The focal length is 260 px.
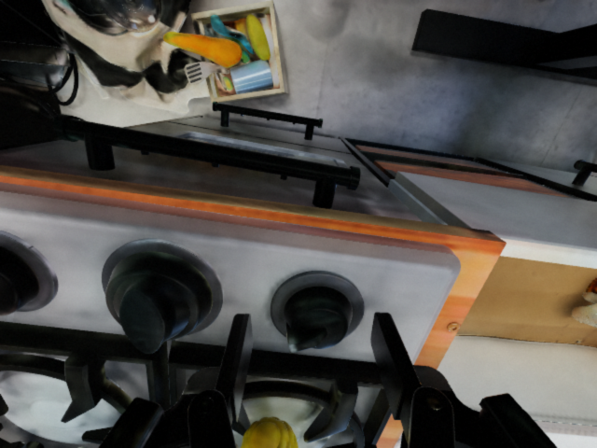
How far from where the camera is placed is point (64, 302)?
0.457 feet

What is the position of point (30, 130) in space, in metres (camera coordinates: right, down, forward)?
(-0.557, -0.195, 0.544)

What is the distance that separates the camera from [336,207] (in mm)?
198

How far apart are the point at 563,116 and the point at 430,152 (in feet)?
1.099

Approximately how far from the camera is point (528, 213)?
210 mm

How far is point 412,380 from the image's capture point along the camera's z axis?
0.311 ft

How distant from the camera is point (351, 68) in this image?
1.931ft

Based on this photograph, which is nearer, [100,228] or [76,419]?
[100,228]

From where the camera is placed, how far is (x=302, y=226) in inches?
5.20

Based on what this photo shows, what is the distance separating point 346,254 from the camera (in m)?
0.127

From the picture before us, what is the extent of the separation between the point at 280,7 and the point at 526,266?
621mm

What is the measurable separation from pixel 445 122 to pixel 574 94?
29.5 cm

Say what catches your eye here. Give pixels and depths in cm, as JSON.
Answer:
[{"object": "stove knob", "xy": [320, 312], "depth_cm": 12.3}]

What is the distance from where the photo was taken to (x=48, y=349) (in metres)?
0.137

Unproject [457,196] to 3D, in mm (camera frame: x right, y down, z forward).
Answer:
(135, -23, 223)

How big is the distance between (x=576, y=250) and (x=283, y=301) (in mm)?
176

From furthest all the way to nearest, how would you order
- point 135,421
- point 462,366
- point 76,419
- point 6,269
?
1. point 462,366
2. point 76,419
3. point 6,269
4. point 135,421

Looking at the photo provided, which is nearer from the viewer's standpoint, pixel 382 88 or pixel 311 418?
pixel 311 418
